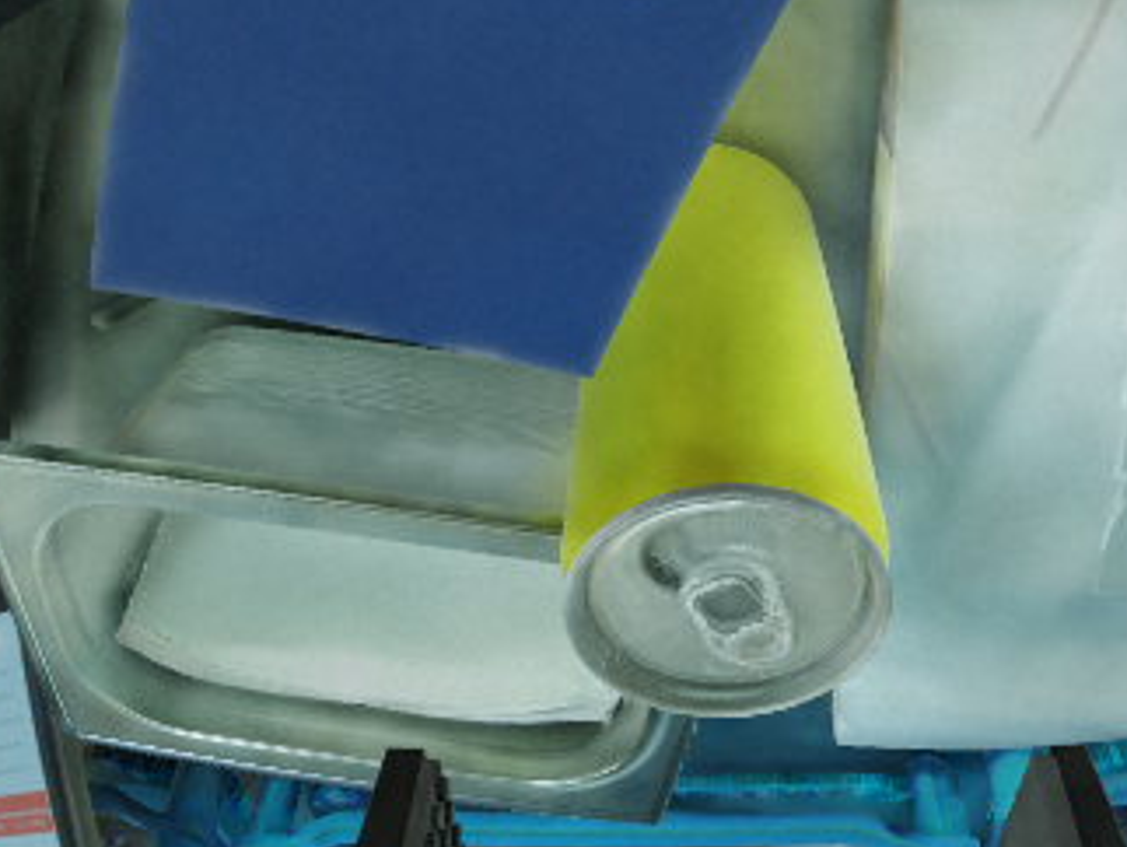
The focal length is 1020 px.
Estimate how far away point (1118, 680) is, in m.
0.345
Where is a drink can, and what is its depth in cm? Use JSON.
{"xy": [729, 442], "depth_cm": 14.4}
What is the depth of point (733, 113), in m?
0.223
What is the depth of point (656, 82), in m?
0.070
